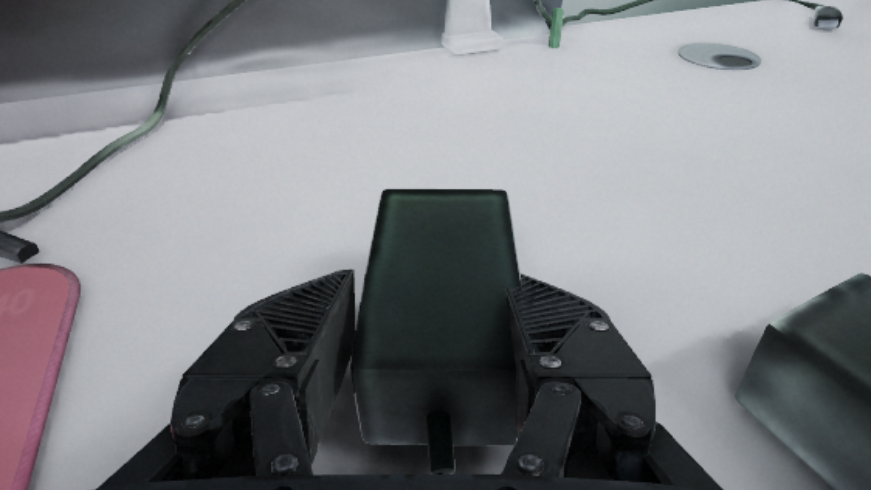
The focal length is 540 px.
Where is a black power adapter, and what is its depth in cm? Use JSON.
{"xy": [444, 264], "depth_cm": 16.9}
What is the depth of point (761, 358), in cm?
16.2
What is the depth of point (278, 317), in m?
0.140
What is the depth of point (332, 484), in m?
0.060
